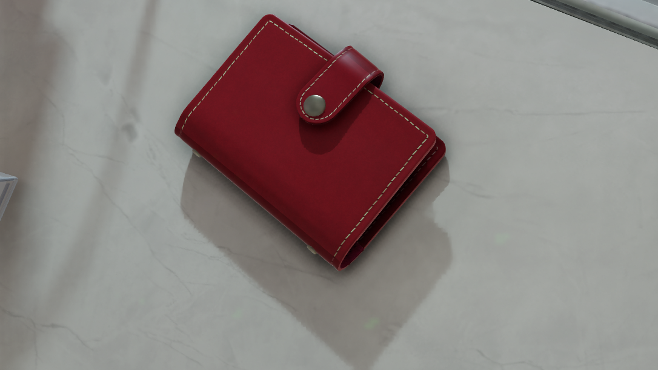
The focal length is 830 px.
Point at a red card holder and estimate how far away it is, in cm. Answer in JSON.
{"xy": [317, 109], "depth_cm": 36.3}
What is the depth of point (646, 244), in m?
0.34
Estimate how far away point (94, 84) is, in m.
0.42
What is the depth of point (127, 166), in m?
0.40
